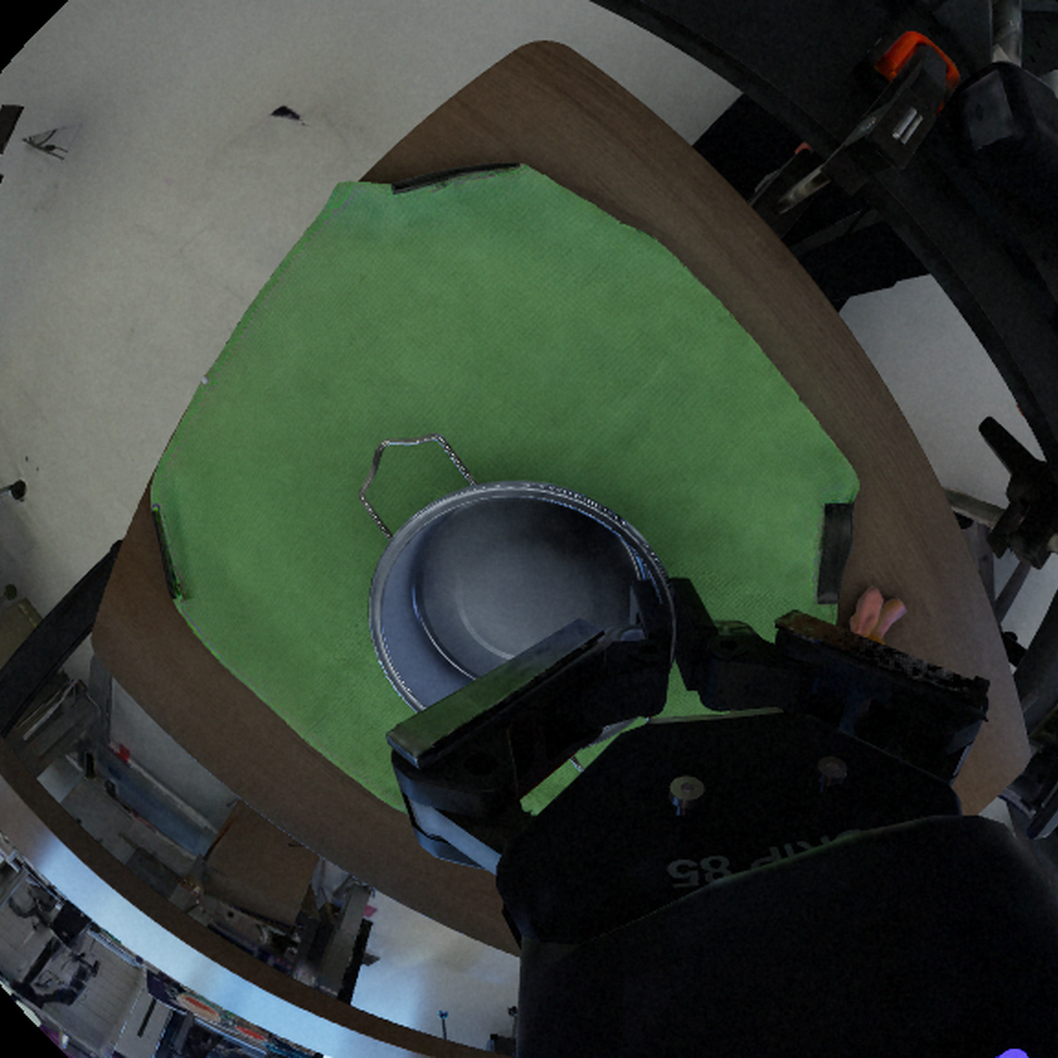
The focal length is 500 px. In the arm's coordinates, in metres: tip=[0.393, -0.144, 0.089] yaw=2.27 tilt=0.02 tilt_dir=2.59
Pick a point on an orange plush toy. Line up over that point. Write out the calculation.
Orange plush toy: at (871, 619)
Going straight down, the gripper lands at: (640, 567)
Gap right in the image: about 0.117 m
Gap up in the image: about -0.029 m
Image right, in the arm's axes = (cos(yaw), sin(yaw)) = (cos(2.27), sin(2.27)) = (-0.644, 0.765)
Image up, in the arm's axes = (-sin(yaw), cos(yaw)) = (-0.765, -0.644)
Move = gap right * image right + gap up * image up = 0.117 * (-0.644, 0.765) + (-0.029) * (-0.765, -0.644) = (-0.053, 0.108) m
Target = tip + move = (0.393, -0.144) + (-0.053, 0.108) = (0.340, -0.036) m
Length of the move = sqrt((-0.053)^2 + 0.108^2) = 0.120 m
Lined up already (within 0.02 m)? 0.120 >= 0.02, so no
